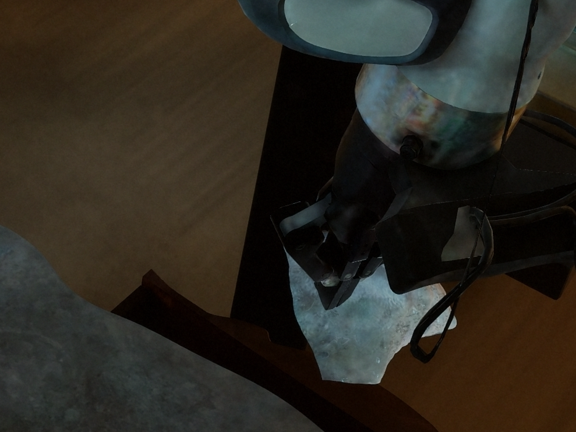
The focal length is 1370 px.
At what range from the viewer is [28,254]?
932 millimetres

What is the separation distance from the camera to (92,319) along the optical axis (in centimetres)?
90.2

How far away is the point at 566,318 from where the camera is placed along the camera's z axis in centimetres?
171.2

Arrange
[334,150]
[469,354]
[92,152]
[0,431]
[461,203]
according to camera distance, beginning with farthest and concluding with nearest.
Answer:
[92,152] → [469,354] → [334,150] → [0,431] → [461,203]

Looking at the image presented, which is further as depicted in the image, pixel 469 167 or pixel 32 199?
pixel 32 199

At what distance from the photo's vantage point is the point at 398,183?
0.728 meters

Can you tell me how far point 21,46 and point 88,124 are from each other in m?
0.174

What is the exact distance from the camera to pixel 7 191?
5.597 feet

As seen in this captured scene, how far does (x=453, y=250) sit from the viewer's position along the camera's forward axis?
0.695 metres

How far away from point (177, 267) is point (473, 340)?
369 millimetres

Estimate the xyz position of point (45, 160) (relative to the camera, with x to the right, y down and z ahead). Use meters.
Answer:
(-0.309, -0.071, 1.753)

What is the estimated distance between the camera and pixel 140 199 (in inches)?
68.23

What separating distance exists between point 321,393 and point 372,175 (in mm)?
362

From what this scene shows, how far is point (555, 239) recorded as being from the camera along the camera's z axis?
2.370 ft

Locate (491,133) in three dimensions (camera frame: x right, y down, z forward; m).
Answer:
(0.106, -0.043, 0.712)

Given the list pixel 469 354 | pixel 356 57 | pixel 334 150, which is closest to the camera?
pixel 356 57

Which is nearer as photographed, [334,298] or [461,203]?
[461,203]

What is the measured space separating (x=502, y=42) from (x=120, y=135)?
3.920 ft

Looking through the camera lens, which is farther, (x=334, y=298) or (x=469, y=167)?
(x=334, y=298)

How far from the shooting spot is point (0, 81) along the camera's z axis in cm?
183.9

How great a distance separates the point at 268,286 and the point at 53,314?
30.3 centimetres

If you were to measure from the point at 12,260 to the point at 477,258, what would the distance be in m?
0.362

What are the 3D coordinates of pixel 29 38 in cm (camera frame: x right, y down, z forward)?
(-35.8, -24.6, 190.8)
